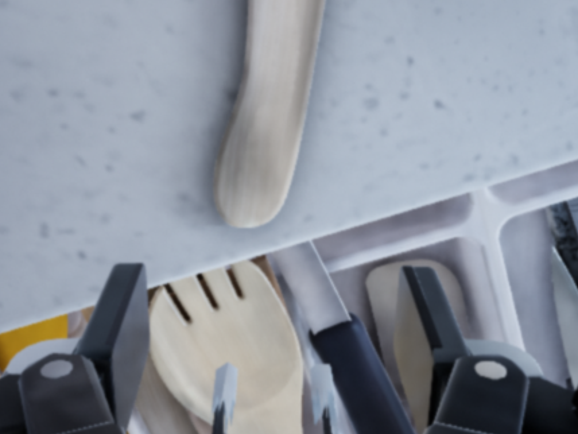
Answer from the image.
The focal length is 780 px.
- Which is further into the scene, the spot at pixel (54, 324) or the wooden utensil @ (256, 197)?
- The spot at pixel (54, 324) is further away.
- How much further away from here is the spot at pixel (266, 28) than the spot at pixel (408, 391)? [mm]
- The spot at pixel (266, 28) is 54 millimeters farther back.
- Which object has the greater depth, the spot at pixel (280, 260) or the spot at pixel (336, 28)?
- The spot at pixel (280, 260) sits farther back.
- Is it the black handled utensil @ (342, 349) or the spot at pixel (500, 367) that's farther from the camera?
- The black handled utensil @ (342, 349) sits farther back.
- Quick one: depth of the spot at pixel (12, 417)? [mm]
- Around 120 millimeters.
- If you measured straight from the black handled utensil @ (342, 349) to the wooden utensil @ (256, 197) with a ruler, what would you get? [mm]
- Best guess: 157 millimeters.
